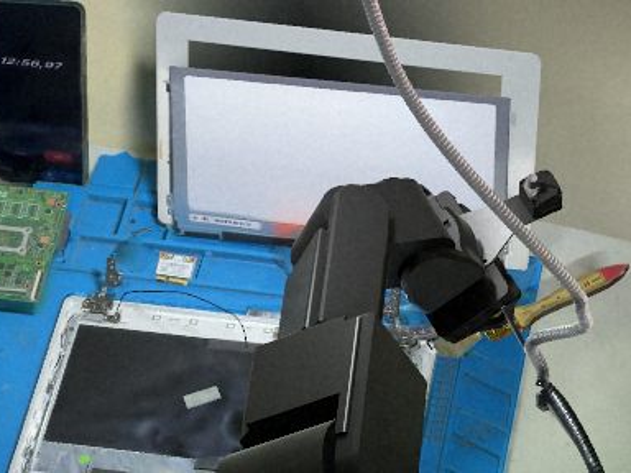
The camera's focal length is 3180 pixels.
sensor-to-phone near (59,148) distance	2.63 m
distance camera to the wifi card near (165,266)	2.57 m
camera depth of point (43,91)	2.61 m
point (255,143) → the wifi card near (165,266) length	0.13 m
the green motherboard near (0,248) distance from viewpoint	2.57 m
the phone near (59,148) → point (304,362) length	0.54 m
